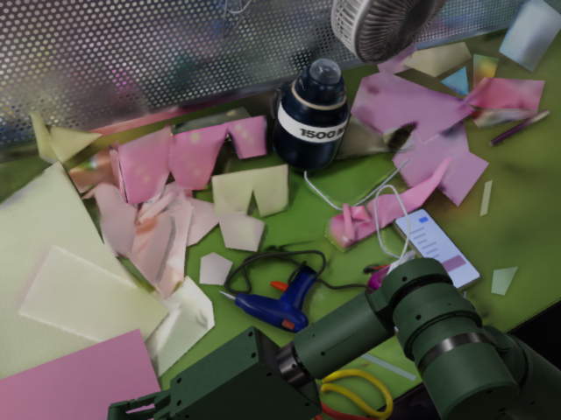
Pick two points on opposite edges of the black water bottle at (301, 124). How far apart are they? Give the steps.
True size: about 12.5 cm
Opposite edges: (272, 116), (341, 137)
Apparent size = sqrt((341 - 272)^2 + (137 - 116)^2) = 72 px
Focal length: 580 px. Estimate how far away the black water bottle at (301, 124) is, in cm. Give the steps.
Distance = focal length * true size / apparent size = 580 * 12.5 / 72 = 100.7 cm
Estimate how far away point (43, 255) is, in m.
0.816
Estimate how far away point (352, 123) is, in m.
1.112
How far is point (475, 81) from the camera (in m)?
1.283
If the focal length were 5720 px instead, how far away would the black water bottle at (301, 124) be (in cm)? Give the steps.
Distance = focal length * true size / apparent size = 5720 * 12.5 / 72 = 993.1 cm
